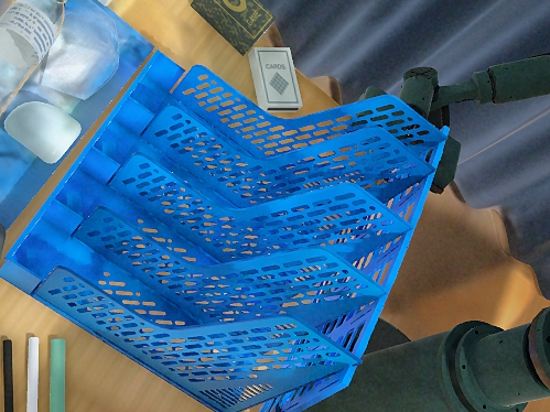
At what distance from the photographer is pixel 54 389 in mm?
797

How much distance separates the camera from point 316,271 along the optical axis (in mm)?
739

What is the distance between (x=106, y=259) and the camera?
87.7 cm

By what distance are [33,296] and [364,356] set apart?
0.665m

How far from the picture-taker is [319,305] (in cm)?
78.4

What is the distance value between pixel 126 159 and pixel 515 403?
0.618 m

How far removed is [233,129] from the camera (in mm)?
1002

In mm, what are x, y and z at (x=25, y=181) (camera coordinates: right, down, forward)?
(-273, -27, 859)

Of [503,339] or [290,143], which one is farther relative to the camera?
[503,339]

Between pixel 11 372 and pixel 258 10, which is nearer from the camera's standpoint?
pixel 11 372

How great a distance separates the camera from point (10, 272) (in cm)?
80.1

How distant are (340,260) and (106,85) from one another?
408 mm

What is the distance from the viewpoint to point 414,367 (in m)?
1.153

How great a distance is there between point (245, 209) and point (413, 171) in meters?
0.184

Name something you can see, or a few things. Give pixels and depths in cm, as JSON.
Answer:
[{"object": "clear water bottle", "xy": [21, 32], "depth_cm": 85.1}, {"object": "blue plastic container", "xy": [62, 232], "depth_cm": 86.9}, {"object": "green highlighter", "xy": [55, 385], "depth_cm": 79.9}]

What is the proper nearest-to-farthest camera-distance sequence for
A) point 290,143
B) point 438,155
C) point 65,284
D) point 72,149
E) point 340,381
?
point 340,381, point 65,284, point 438,155, point 72,149, point 290,143

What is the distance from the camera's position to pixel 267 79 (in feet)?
3.509

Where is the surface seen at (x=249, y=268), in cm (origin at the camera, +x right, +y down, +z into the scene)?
(-2.5, 6.2, 78.0)
